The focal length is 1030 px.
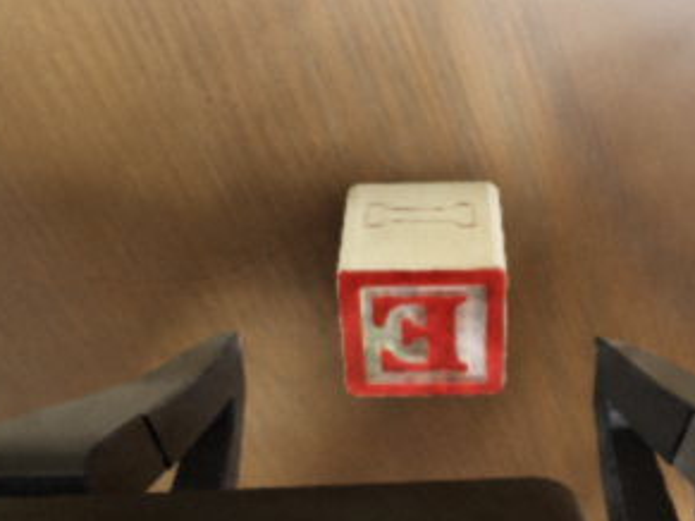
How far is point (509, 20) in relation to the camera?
7.26 inches

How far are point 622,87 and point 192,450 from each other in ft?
0.33

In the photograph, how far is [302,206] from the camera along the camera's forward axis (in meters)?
0.21

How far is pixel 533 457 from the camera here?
247mm

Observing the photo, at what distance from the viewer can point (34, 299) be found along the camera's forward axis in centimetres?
22.9

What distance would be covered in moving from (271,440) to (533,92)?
0.11 metres

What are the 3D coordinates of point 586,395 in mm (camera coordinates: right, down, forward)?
(55, 31, 235)

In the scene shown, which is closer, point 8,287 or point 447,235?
point 447,235

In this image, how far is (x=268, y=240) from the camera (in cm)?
21.6

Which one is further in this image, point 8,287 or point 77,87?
point 8,287

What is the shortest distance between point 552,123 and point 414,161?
0.03 metres

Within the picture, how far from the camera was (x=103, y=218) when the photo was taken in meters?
0.22

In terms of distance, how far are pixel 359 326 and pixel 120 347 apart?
7.1 cm

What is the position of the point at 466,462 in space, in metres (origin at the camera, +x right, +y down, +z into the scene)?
(0.029, 0.049, 0.250)

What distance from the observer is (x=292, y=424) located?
0.25 m

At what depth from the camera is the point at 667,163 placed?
19.9cm

